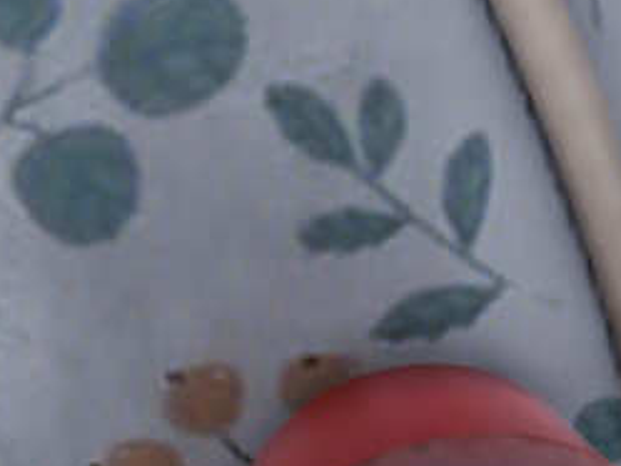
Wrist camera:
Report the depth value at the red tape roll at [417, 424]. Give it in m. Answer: 0.120 metres
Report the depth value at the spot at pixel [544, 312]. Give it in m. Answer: 0.157 metres
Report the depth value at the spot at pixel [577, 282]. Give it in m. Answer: 0.157 metres
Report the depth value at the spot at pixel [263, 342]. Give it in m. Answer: 0.155 metres
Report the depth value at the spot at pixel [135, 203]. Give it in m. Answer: 0.150 metres
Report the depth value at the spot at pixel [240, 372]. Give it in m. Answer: 0.156 metres
